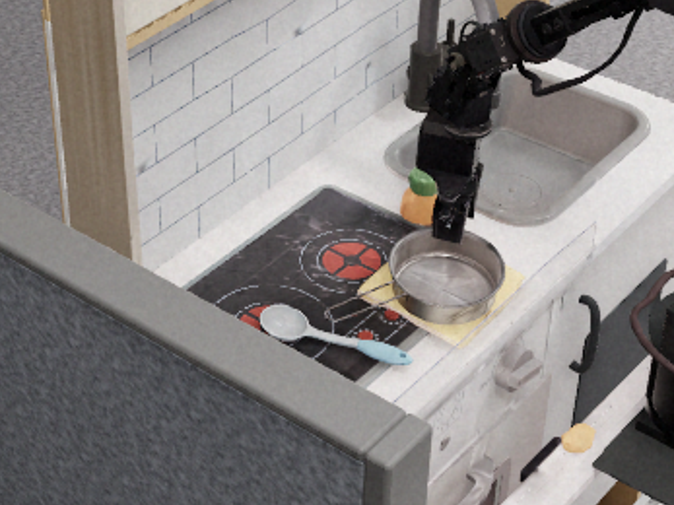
Along the viewing direction, how far away is the spot at pixel (18,492)?
Answer:
1.16 m
the depth at the silver metal pan @ (443,276)?
Answer:
1.33 m
Range to the spot at pixel (317,338)?
Answer:
1.28 m
please estimate depth for the spot at pixel (496,449)
Answer:
1.41 m
which of the spot at pixel (245,298) and the spot at pixel (575,107) does the camera see from farther away
Answer:
the spot at pixel (575,107)
